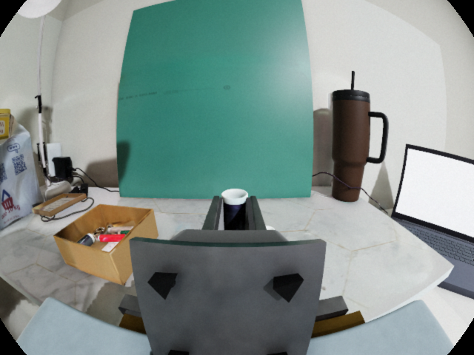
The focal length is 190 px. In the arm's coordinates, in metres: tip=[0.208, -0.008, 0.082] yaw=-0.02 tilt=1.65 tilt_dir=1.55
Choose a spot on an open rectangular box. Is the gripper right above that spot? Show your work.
Open rectangular box: pixel (116, 260)
Where the gripper would land: (235, 305)
Error right in the image ≈ -0.138 m
Error up in the image ≈ 0.016 m
Image right, in the arm's axes = (cos(yaw), sin(yaw)) = (cos(-0.02), sin(-0.02)) = (1.000, -0.020)
Image up, in the arm's axes = (-sin(yaw), cos(yaw)) = (0.020, 1.000)
Move = error right * image right + error up * image up = -0.138 * (1.000, -0.020) + 0.016 * (0.020, 1.000) = (-0.138, 0.019) m
New position = tip + move = (0.208, -0.008) + (-0.138, 0.019) = (0.070, 0.011) m
Distance to move = sqrt((-0.138)^2 + 0.019^2) = 0.139 m
Lined up (within 0.02 m)? 0.139 >= 0.02, so no
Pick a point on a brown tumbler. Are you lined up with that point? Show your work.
Brown tumbler: pixel (355, 112)
Where the gripper would land: (235, 305)
Error right in the image ≈ 0.263 m
Error up in the image ≈ 0.246 m
Image right, in the arm's axes = (cos(yaw), sin(yaw)) = (cos(-0.02), sin(-0.02)) = (1.000, -0.020)
Image up, in the arm's axes = (-sin(yaw), cos(yaw)) = (0.020, 1.000)
Move = error right * image right + error up * image up = 0.263 * (1.000, -0.020) + 0.246 * (0.020, 1.000) = (0.268, 0.241) m
New position = tip + move = (0.208, -0.008) + (0.268, 0.241) = (0.476, 0.233) m
Distance to move = sqrt(0.268^2 + 0.241^2) = 0.360 m
Lined up (within 0.02 m)? 0.360 >= 0.02, so no
